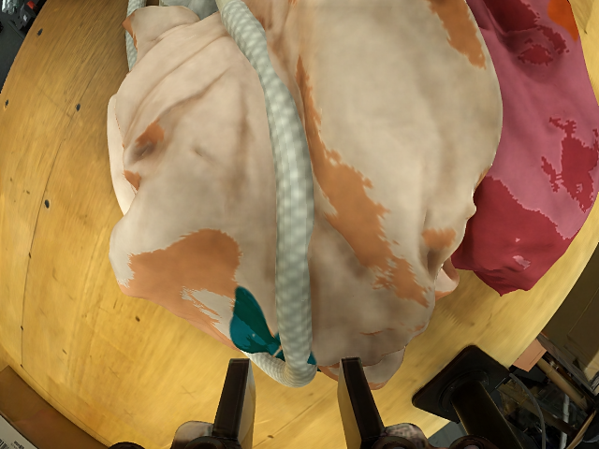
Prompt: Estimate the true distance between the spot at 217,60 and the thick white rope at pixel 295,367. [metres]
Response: 0.117 metres

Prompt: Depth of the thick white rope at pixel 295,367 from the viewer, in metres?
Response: 0.102 metres

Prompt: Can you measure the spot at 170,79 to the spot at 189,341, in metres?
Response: 0.191 metres

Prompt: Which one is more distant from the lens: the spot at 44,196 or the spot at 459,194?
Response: the spot at 44,196

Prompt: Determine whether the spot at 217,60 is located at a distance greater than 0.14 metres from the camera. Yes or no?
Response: no

